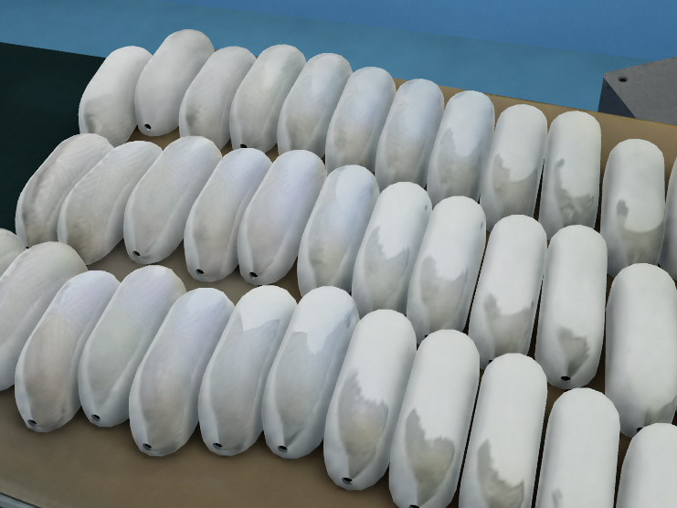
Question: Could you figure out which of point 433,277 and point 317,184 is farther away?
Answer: point 317,184

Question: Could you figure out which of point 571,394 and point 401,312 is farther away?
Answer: point 401,312

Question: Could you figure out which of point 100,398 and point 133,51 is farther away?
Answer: point 133,51

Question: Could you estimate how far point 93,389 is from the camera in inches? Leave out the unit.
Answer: 17.9

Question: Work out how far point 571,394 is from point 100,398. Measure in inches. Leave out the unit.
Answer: 9.1

